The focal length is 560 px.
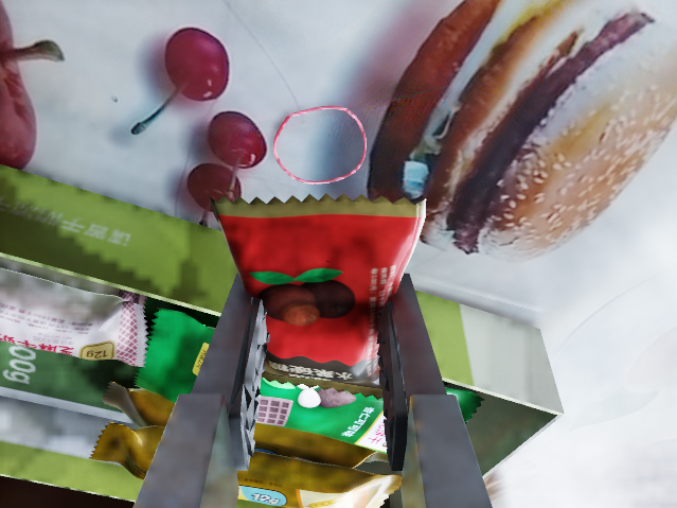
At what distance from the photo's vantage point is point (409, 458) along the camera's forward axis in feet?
0.294

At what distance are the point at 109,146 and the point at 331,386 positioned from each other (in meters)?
0.105

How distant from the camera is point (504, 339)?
220 millimetres

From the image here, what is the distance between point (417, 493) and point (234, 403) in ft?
0.109

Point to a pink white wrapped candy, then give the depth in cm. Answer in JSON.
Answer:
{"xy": [110, 323], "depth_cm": 18.8}

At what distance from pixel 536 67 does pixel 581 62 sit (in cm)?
1.2

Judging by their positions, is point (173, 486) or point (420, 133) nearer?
point (173, 486)

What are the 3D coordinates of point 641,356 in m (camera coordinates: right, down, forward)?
(0.133, 0.045, 0.246)

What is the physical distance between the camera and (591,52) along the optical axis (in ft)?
0.509

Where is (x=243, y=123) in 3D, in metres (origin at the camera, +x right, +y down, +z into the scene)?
(-0.030, -0.040, 0.173)

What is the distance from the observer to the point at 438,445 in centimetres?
8.0

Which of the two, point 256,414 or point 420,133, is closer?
point 256,414

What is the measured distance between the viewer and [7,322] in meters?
0.182

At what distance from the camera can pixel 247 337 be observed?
10.9 centimetres

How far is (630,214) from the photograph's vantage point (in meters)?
0.193

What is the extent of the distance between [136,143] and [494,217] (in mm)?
123

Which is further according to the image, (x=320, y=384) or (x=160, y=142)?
(x=160, y=142)

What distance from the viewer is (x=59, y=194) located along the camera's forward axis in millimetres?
186

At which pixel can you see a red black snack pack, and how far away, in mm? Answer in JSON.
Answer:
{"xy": [307, 252], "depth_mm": 111}
